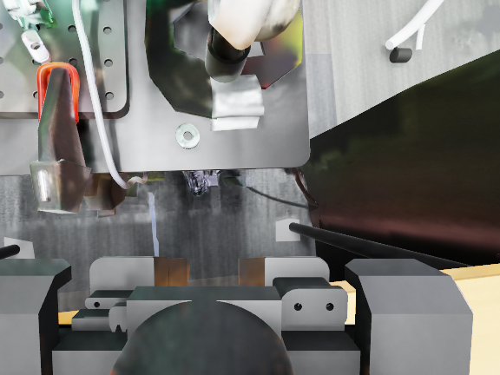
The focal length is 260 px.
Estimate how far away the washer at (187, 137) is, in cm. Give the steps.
True span ≈ 2.1 cm
Opposite edges: (187, 123), (187, 149)
Span in pixels = 149 − 123 = 26 px
Depth = focal length × true span ÷ span in pixels = 260 × 2.1 ÷ 26 = 21.0 cm
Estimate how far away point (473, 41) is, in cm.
122.7
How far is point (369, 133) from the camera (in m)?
0.662
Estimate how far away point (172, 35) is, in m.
0.215
